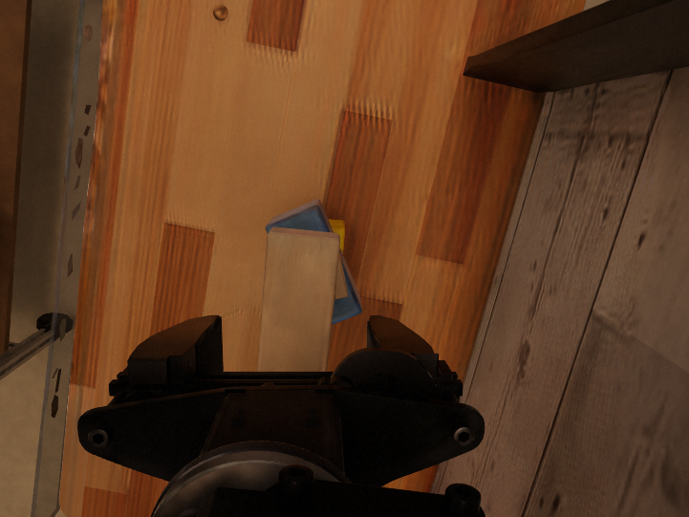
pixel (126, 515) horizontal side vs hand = left
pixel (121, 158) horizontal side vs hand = left
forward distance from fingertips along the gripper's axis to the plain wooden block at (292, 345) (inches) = 1.0
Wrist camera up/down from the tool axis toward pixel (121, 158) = up
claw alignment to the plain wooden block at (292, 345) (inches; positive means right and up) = (-0.1, -0.4)
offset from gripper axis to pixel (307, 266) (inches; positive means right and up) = (+0.2, +0.9)
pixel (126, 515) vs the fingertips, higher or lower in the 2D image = lower
